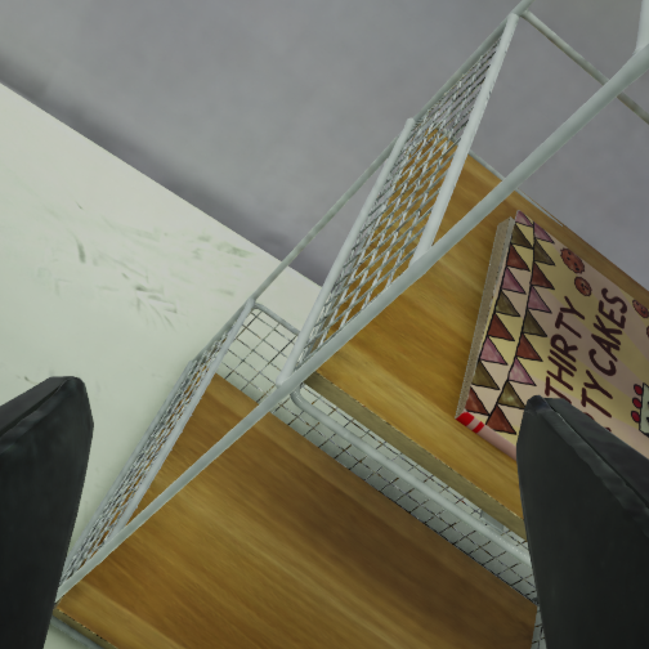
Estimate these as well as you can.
Prompt: what depth is the spot at pixel 31,600 at
A rough figure will do. Don't use digits.
Response: Thirteen centimetres

Prompt: depth of the spot at pixel 247,168
A rough figure will do. Don't use digits.
Response: Seventy centimetres

Prompt: Tell me how far it is between the spot at pixel 62,502 and the spot at pixel 613,622. A rough figure will do. Don't use digits.
Response: Eight centimetres

Prompt: Could you tell me how far apart the spot at pixel 263,131 and the spot at pixel 28,52 really are? A rough figure will do. Don't use digits.
Response: Seventeen centimetres

